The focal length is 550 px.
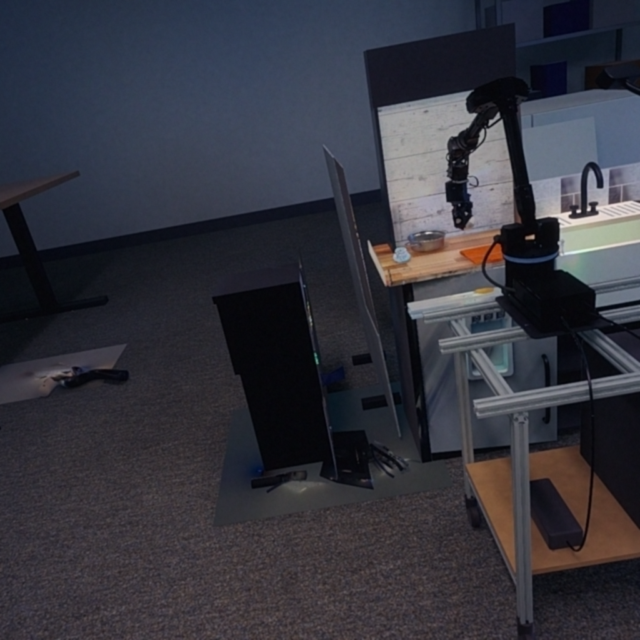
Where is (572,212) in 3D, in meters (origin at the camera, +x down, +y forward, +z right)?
(-0.274, 1.418, 0.645)

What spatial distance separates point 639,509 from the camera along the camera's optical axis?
3.042 feet

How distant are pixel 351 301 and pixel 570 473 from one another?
1.564 m

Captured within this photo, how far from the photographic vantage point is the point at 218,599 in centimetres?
117.0

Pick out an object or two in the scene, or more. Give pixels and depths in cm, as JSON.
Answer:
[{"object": "silver metal pot", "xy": [425, 242], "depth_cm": 135.3}]

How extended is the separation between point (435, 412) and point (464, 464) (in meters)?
0.216

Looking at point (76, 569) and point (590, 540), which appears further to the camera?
point (76, 569)

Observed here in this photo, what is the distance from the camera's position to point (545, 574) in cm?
109.2

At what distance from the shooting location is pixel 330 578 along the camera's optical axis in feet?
3.841

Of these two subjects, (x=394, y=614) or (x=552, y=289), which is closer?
(x=552, y=289)

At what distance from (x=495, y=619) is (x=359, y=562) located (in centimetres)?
29.7

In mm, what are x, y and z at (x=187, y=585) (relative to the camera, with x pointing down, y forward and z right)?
(584, 1217, -291)

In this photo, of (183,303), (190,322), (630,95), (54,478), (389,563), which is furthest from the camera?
(183,303)

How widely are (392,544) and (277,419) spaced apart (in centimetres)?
43.1

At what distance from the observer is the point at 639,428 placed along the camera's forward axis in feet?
2.897

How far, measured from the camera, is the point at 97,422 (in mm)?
1940

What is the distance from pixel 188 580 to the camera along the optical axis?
1231 mm

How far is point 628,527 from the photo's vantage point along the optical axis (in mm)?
955
